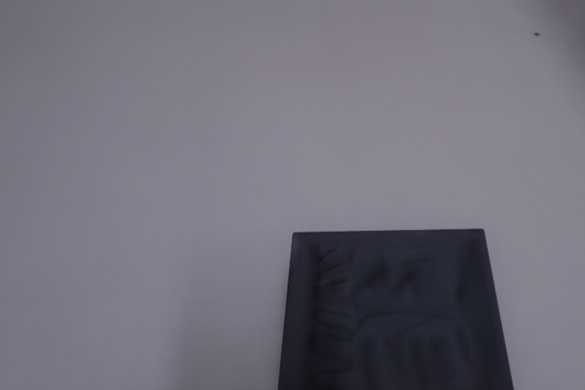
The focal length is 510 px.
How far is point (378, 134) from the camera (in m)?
0.24
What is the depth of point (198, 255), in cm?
20.1
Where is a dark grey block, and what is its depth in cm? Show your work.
Position in the image: (432, 376)
Edge pixels: (281, 350), (506, 350)
Size in pixels = 506 − 281 = 225 px
Physical size ≈ 5.3 cm
Depth = focal length × physical size ÷ size in pixels = 510 × 5.3 ÷ 225 = 12.0 cm
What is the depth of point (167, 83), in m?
0.27
